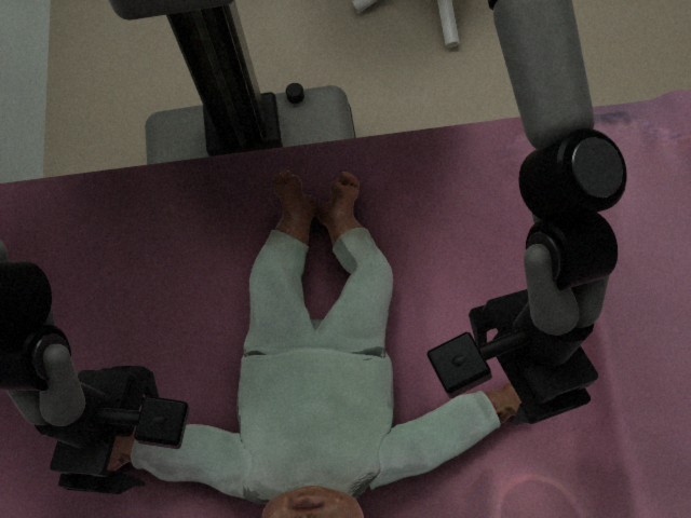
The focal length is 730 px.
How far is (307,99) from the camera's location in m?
1.659

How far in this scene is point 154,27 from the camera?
1.994 metres

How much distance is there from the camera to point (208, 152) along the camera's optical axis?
5.027ft

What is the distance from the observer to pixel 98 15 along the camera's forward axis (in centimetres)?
201.9

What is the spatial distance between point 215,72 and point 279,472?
774mm

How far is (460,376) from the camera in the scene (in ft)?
1.999

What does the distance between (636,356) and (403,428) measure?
0.940 ft

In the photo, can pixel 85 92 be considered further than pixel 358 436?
Yes

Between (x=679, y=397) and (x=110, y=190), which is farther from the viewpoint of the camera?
(x=110, y=190)

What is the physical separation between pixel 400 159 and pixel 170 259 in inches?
12.83

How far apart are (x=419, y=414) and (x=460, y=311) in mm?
135

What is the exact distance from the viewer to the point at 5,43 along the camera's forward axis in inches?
67.90

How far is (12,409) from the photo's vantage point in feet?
2.857

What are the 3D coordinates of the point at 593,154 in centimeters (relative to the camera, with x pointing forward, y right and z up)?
(54.4, 18.4, 7.7)

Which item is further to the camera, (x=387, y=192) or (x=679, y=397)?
(x=387, y=192)

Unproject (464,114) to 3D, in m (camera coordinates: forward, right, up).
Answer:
(1.841, 0.300, 0.363)

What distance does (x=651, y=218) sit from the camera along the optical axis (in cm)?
91.7

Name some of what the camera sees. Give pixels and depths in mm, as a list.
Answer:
- stool (446, 23): 1890 mm
- baby doll (344, 377): 805 mm
